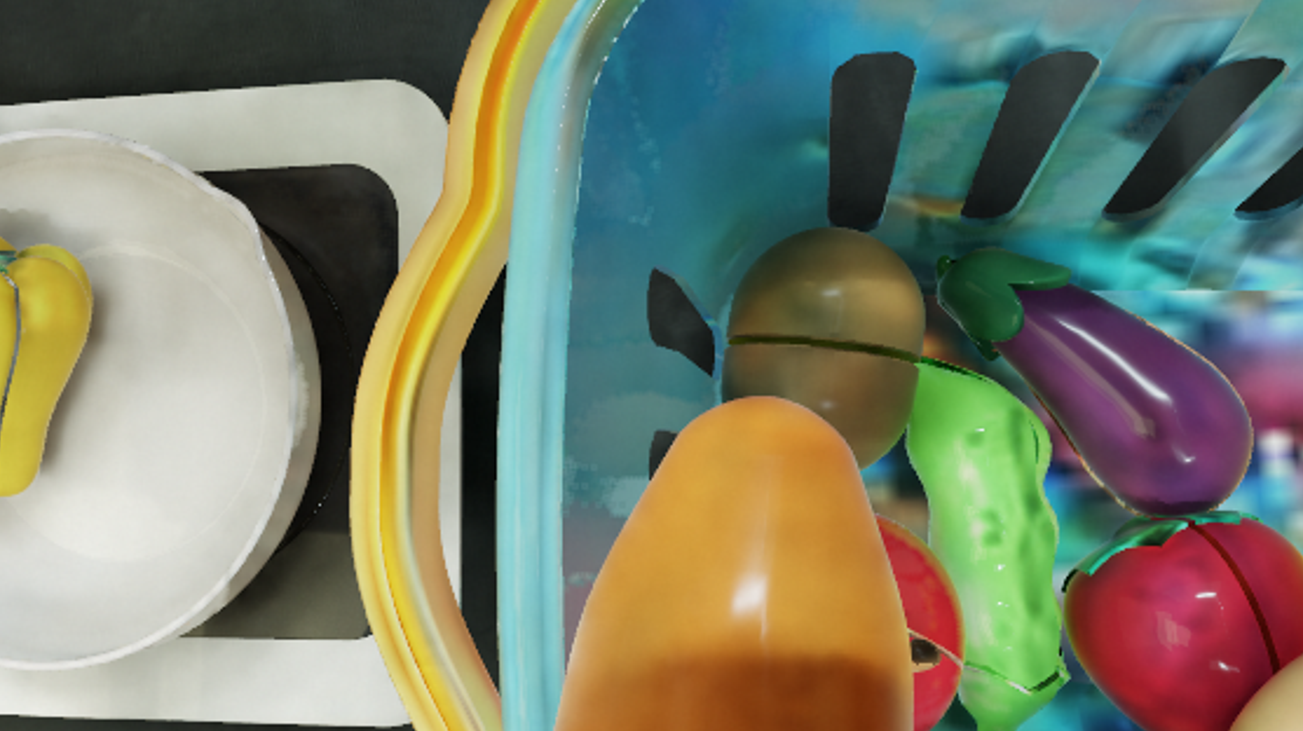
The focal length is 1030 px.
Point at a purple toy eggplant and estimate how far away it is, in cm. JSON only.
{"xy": [1133, 427], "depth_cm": 22.0}
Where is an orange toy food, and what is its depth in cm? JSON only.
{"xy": [699, 697], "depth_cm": 8.1}
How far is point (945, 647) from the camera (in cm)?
21.2
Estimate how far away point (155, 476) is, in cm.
25.0
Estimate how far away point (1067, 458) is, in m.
0.25
